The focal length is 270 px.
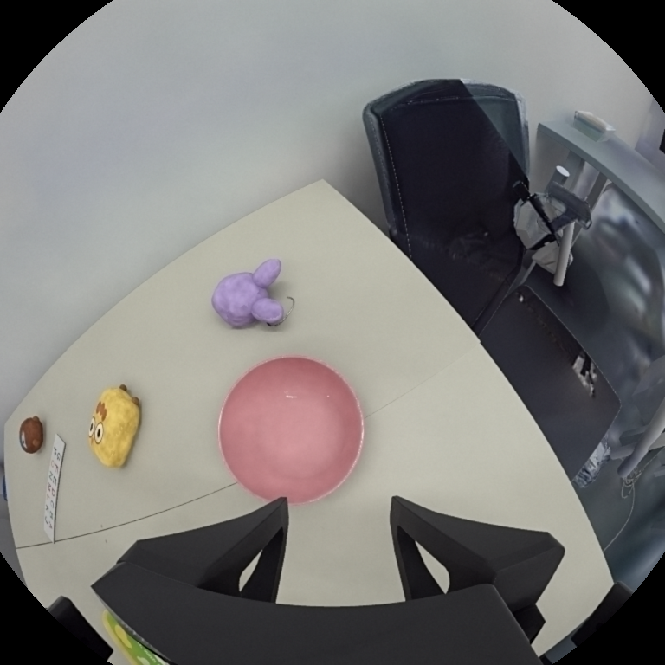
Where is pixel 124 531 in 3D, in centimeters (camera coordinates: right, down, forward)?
(-28.7, 27.4, 22.8)

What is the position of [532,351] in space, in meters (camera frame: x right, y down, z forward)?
(0.482, 0.045, 0.541)

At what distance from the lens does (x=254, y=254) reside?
0.39m

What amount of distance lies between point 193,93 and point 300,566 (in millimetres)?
574

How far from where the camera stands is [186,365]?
1.062 feet

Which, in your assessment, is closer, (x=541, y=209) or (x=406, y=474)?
(x=406, y=474)

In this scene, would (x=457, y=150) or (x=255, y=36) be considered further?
(x=457, y=150)

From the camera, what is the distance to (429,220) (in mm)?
411

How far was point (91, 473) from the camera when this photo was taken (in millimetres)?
273

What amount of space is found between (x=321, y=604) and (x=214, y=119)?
60.3 centimetres

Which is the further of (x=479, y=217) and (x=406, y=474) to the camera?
(x=479, y=217)

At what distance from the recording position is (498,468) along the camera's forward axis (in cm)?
21.0

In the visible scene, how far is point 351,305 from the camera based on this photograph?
31.9 cm

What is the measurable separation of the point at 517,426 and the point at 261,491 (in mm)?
254

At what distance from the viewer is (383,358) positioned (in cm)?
28.3

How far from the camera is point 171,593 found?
0.96 inches

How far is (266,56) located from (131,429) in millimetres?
538
